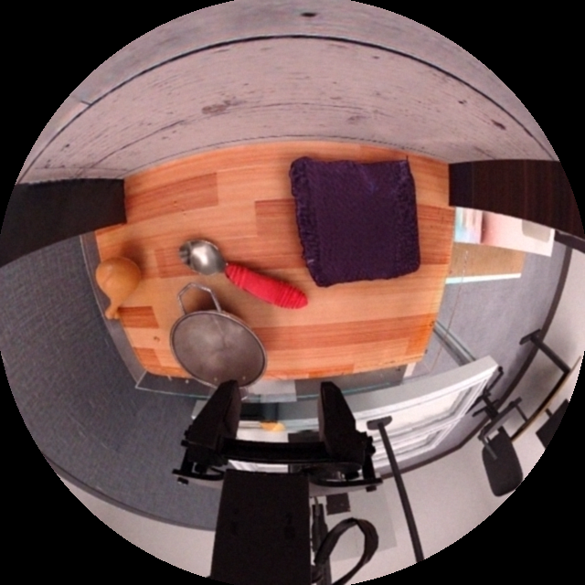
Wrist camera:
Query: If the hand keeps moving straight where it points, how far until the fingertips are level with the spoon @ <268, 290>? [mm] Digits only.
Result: 74
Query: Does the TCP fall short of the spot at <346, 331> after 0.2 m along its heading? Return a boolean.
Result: False
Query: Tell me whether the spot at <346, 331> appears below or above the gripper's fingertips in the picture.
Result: Above
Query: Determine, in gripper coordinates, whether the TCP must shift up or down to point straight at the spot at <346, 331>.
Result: down
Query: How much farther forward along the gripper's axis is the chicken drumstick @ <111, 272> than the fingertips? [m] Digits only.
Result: 0.048
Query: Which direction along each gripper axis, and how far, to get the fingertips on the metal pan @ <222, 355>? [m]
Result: left by 0.070, down by 0.048, forward by 0.084
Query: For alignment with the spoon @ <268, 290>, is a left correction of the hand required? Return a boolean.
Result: True
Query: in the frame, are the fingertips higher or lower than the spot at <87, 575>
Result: Higher
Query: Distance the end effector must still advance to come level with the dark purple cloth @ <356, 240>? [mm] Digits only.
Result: 82
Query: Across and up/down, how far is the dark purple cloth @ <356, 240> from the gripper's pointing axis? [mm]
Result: right by 61, up by 79
